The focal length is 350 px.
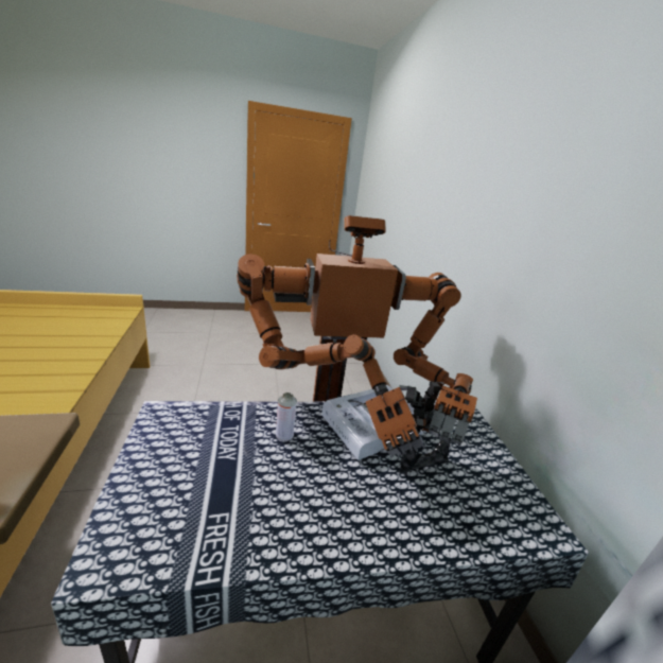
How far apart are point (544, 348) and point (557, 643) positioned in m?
1.096

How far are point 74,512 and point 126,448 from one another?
92.7 cm

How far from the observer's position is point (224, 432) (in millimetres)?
1282

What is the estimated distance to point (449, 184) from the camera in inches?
80.36

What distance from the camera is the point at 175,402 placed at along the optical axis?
1.396 m

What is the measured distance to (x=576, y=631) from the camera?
1249mm

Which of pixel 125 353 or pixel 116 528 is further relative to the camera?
pixel 125 353

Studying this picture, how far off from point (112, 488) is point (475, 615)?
153.2 centimetres

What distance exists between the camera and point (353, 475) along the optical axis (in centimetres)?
117.0

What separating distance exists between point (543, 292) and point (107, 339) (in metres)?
2.342

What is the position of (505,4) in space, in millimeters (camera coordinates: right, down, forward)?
(814, -1531, 1589)

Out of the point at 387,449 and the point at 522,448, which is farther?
the point at 522,448

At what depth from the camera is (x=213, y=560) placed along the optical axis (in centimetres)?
88.6

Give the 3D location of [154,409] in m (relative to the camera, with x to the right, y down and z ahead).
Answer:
(-0.668, 0.292, 1.345)

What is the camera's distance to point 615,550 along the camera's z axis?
1115mm

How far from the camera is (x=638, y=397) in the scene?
1.047m

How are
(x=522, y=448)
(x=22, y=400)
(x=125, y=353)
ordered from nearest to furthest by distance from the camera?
(x=522, y=448) < (x=22, y=400) < (x=125, y=353)
